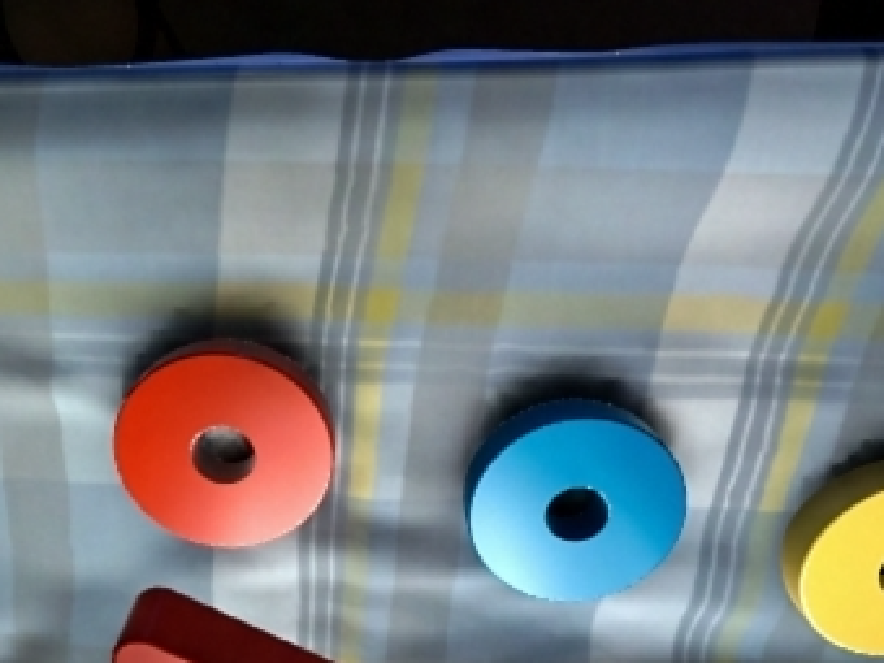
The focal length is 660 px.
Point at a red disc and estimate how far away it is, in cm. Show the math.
Pixel: (188, 497)
Edge pixels: (115, 442), (334, 442)
Size in pixels = 334 - 115 = 219 px
Real size ≈ 4.4 cm
Depth = focal length × real size / size in pixels = 660 × 4.4 / 219 = 13.3 cm
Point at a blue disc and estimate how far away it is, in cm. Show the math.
Pixel: (573, 430)
Edge pixels: (463, 500), (686, 500)
Size in pixels = 686 - 463 = 223 px
Real size ≈ 4.5 cm
Depth = focal length × real size / size in pixels = 660 × 4.5 / 223 = 13.3 cm
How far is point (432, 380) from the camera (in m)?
0.137
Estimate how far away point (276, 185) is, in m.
0.121
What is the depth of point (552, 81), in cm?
11.7
